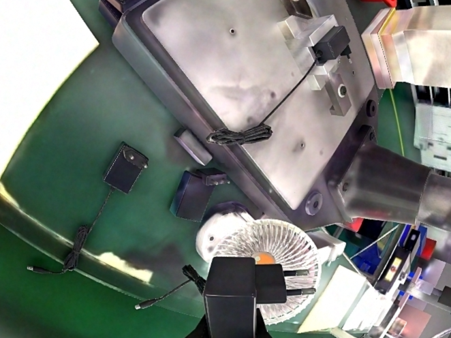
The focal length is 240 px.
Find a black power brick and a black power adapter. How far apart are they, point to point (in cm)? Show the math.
Black power brick: pixel (195, 206), depth ≈ 33.8 cm
Black power adapter: pixel (118, 169), depth ≈ 26.0 cm
Offset across the image ≈ 9.7 cm
Depth offset = 33.8 − 26.0 = 7.8 cm
Total distance = √(offset across the image² + depth offset²) = √(9.7² + 7.8²) = 12.4 cm
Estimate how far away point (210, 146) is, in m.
0.32
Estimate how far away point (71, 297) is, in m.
0.25
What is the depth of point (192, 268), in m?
0.27
